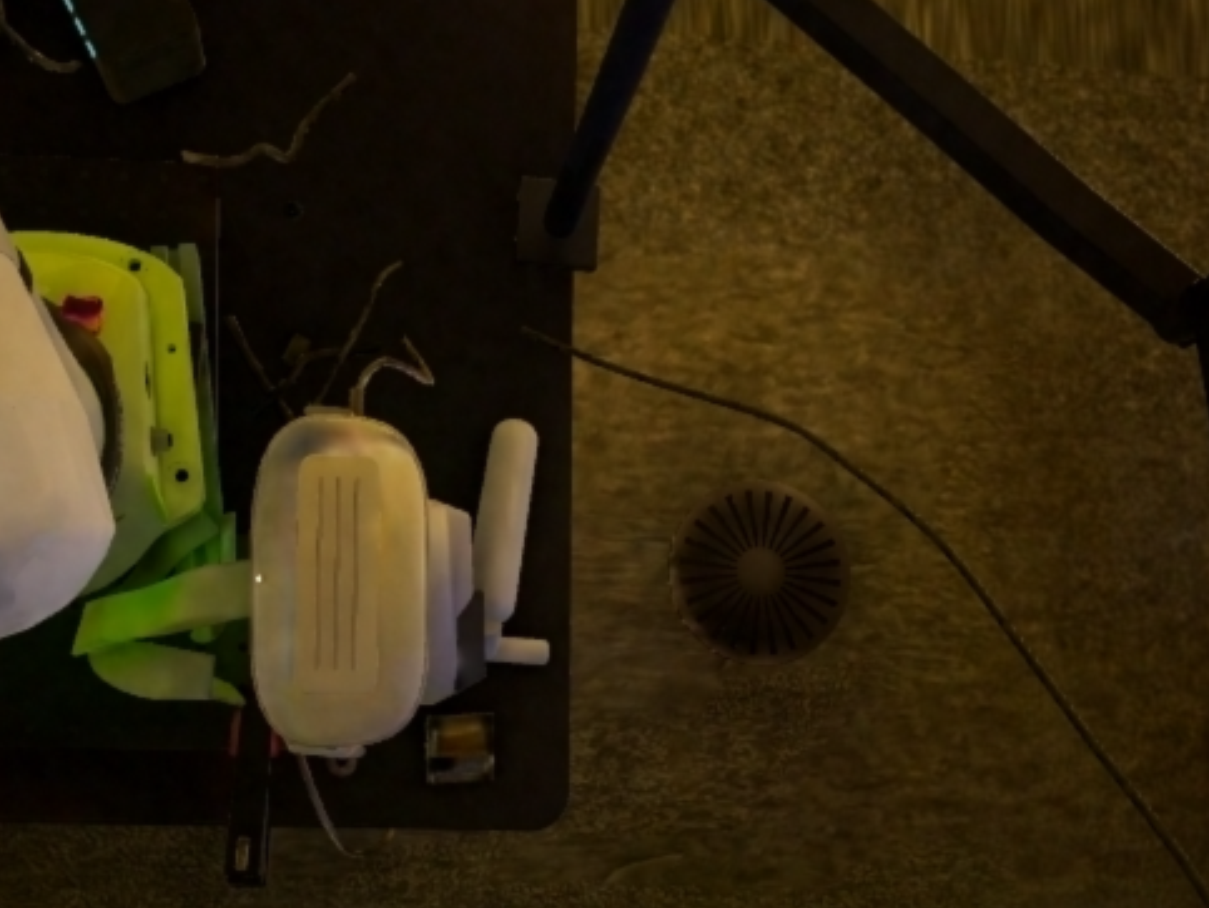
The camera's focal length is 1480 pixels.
What width must the gripper clear to close on the small box?
Answer:
0.043 metres
In this picture, how far from the camera is the white rounded casing at pixel 307,608?
Answer:
0.730 metres
camera to the small box distance pls
Answer:
0.939 metres
